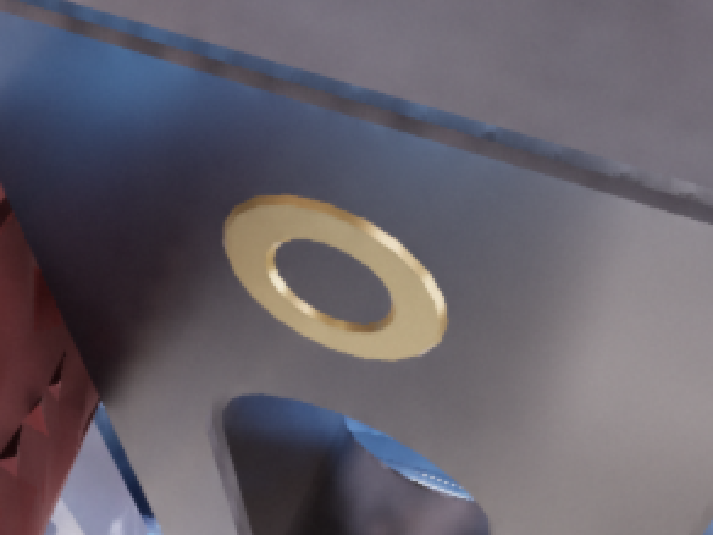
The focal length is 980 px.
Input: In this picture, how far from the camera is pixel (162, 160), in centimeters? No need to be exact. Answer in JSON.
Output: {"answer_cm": 4}
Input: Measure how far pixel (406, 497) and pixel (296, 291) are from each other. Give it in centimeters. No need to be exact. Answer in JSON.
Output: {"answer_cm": 6}
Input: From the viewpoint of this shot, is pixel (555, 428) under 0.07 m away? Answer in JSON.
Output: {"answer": true}
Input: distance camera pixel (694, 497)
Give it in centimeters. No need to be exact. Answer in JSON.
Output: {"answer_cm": 5}
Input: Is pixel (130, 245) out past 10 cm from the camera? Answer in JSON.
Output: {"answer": false}
